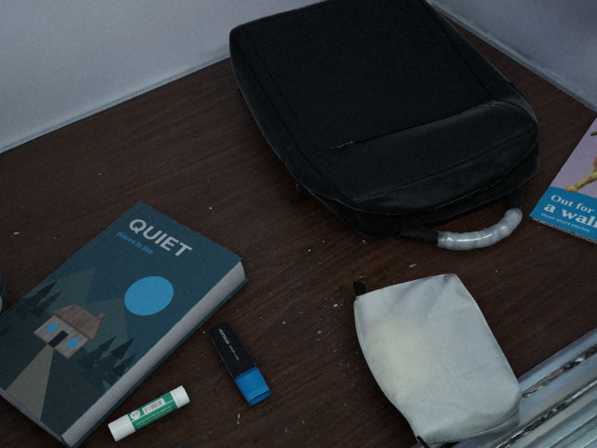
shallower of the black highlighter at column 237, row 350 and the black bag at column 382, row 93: the black highlighter
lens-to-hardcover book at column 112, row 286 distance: 903 millimeters
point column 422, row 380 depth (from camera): 765 millimeters
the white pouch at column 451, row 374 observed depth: 762 millimeters
